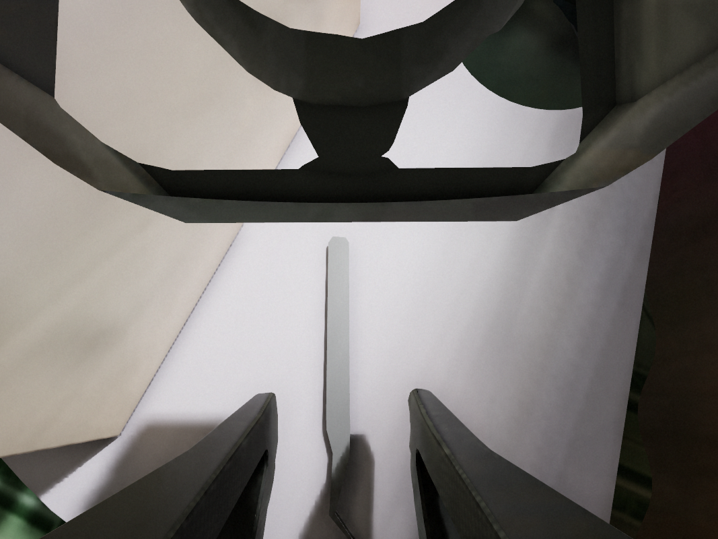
The spot at pixel (337, 411) has a depth from the camera of 139 millimetres.
Comparing how far the spot at pixel (350, 28) and the spot at pixel (3, 163) are from the camera, the nearer is the spot at pixel (3, 163).
In camera coordinates, the spot at pixel (94, 215) has a depth of 87 millimetres.
The distance from the camera to the spot at pixel (76, 431) is 114 millimetres.
The Euclidean distance from the spot at pixel (76, 431) to the spot at pixel (167, 498) measures 80 millimetres.
